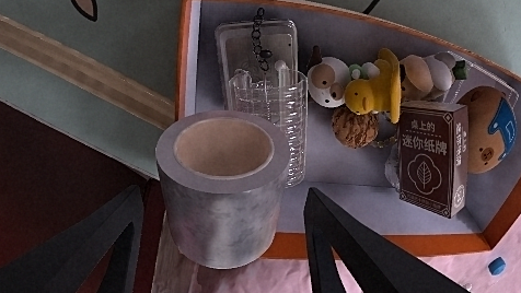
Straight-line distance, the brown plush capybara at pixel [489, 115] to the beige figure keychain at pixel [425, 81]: 4.4 centimetres.
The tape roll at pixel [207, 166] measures 3.9 centimetres across.
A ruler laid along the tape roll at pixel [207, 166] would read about 6.0 centimetres.
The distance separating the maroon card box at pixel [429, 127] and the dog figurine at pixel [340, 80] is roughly 5.5 centimetres.
